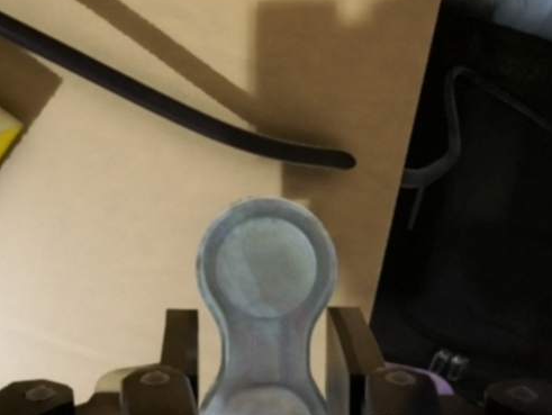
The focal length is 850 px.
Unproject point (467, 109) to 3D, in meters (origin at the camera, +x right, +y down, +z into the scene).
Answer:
(0.175, -0.091, 0.793)

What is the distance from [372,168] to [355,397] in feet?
0.396

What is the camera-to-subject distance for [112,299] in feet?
0.880

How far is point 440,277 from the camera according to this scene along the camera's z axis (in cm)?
82.6

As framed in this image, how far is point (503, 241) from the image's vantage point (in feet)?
2.710

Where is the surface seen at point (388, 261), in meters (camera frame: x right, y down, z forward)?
(0.104, 0.049, 0.814)

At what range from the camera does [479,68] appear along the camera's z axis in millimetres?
1045

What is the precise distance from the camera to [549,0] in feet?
2.710

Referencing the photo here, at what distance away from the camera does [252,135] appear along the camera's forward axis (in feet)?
0.811

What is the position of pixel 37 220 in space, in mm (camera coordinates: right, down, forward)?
(-74, 4, 261)

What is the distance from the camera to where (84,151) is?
0.259 meters

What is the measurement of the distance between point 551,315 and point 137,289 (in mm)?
663

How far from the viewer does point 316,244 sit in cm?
18.6

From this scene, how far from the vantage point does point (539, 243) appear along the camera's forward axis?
0.833 m
